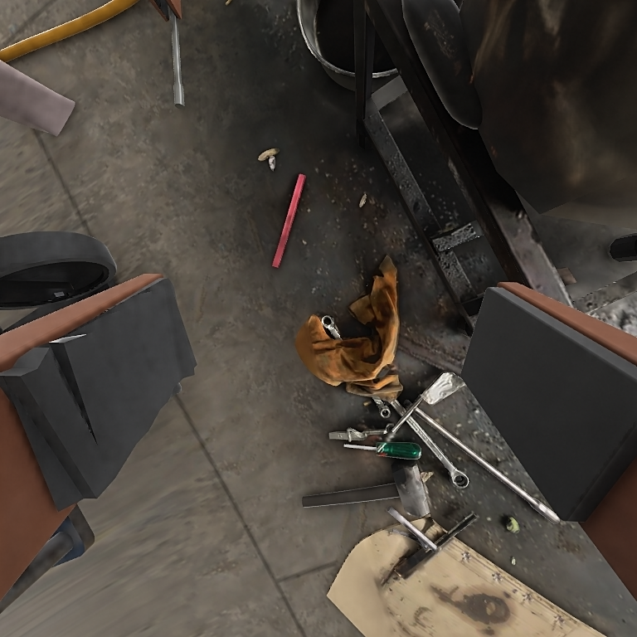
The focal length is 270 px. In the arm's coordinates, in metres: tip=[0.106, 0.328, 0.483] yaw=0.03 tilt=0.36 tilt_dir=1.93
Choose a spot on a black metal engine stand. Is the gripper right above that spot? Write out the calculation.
Black metal engine stand: at (518, 241)
Where the gripper would land: (354, 294)
Offset right in the picture ≈ 0.131 m
Offset up in the picture ≈ 0.049 m
Picture right, in the arm's axes = (cos(yaw), sin(yaw)) = (cos(0.03), sin(0.03)) = (1.000, 0.030)
Picture up, in the arm's axes = (-sin(yaw), cos(yaw)) = (-0.030, 1.000)
Move = offset right × picture right + offset up × picture up = 0.131 × (1.000, 0.030) + 0.049 × (-0.030, 1.000) = (0.130, 0.053) m
Goal = tip + move = (0.106, 0.328) + (0.130, 0.053) = (0.236, 0.381) m
Distance to move = √(0.130² + 0.053²) = 0.140 m
Lined up (within 0.02 m)? 0.140 ≥ 0.02, so no
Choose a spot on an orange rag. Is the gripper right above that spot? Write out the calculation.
Orange rag: at (367, 370)
Where the gripper would land: (354, 294)
Offset right in the picture ≈ 0.027 m
Offset up in the picture ≈ -0.128 m
Picture right, in the arm's axes = (cos(yaw), sin(yaw)) = (cos(0.03), sin(0.03)) = (1.000, 0.030)
Picture up, in the arm's axes = (-sin(yaw), cos(yaw)) = (-0.030, 1.000)
Move = offset right × picture right + offset up × picture up = 0.027 × (1.000, 0.030) + (-0.128) × (-0.030, 1.000) = (0.031, -0.127) m
Goal = tip + move = (0.106, 0.328) + (0.031, -0.127) = (0.137, 0.201) m
Distance to move = √(0.031² + (-0.127)²) = 0.131 m
Lined up (within 0.02 m)? 0.131 ≥ 0.02, so no
